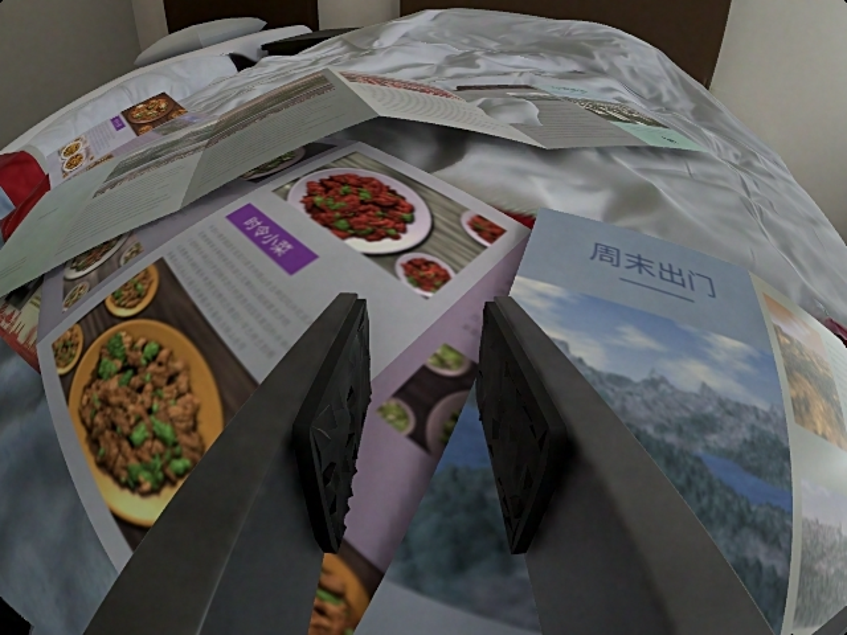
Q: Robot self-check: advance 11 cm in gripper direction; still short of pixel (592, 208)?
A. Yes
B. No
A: A. Yes
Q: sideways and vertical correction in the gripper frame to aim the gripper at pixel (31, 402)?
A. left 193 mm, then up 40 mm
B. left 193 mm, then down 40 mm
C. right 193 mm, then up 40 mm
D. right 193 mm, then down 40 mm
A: B. left 193 mm, then down 40 mm
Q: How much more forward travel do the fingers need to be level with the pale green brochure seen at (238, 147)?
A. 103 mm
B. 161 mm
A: B. 161 mm
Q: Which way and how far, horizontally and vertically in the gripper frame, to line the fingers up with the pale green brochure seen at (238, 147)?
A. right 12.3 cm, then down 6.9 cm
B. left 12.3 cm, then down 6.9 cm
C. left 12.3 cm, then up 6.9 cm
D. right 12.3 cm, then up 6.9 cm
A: C. left 12.3 cm, then up 6.9 cm
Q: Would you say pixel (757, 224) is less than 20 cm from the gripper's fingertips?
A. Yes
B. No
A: B. No
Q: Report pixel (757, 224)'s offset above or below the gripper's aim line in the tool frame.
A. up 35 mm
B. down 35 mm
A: A. up 35 mm
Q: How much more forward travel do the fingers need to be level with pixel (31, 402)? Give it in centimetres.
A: 0.8 cm
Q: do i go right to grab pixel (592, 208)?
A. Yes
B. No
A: A. Yes
